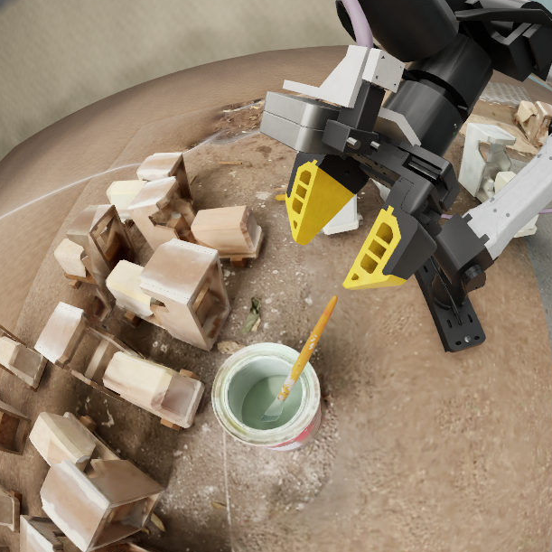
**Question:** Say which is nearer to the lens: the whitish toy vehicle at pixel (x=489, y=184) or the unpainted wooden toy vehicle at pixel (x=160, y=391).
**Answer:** unpainted wooden toy vehicle

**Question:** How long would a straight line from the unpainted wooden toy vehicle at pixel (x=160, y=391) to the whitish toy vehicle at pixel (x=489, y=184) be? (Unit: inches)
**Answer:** 30.9

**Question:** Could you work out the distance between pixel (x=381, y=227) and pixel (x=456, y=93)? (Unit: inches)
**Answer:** 4.3

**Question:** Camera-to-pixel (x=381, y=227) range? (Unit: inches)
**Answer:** 6.3

